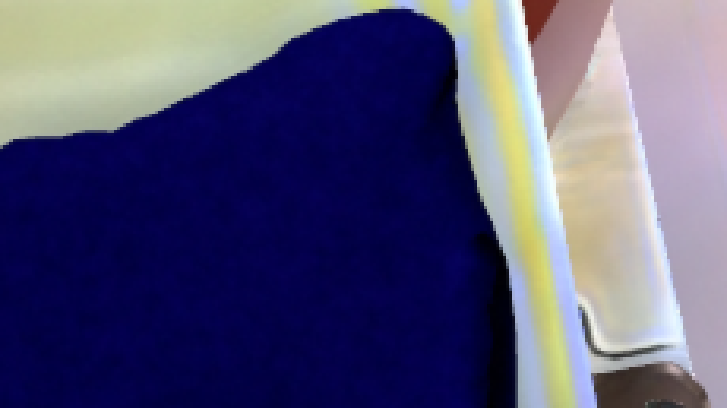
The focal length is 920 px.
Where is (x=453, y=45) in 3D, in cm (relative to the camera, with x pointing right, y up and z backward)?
(1.3, 2.2, -12.6)

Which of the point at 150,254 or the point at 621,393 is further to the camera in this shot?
the point at 621,393

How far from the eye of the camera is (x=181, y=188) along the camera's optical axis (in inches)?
4.86

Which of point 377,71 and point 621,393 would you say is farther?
point 621,393

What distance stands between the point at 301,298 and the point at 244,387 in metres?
0.012

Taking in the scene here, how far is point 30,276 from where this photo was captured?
0.123 metres

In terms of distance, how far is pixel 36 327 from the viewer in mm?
121

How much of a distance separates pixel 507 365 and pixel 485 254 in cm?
1.5

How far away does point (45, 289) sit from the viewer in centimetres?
12.2

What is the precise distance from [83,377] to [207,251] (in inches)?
0.81

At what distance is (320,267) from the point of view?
0.392 ft

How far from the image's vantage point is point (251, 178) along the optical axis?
123 mm

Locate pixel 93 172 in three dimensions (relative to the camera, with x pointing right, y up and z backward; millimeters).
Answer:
(-35, 4, -125)

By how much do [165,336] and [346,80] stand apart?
1.57 inches

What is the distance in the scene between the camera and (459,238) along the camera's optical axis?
121 millimetres

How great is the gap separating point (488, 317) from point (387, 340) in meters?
0.013

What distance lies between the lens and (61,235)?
4.86 inches

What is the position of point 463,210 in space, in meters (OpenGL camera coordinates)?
(0.013, -0.001, -0.122)

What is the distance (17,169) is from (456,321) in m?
0.060

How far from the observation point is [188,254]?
0.121m
